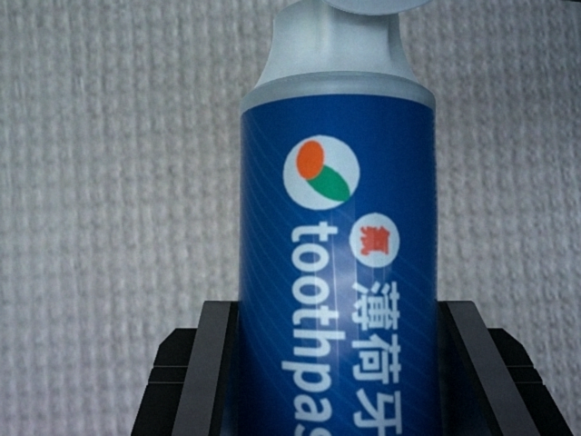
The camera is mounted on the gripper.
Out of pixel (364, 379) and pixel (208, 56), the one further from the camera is pixel (208, 56).
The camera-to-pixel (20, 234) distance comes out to 12.2 inches.
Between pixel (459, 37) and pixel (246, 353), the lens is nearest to pixel (246, 353).
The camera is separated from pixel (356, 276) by 3.8 inches.
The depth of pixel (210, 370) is 3.8 inches.
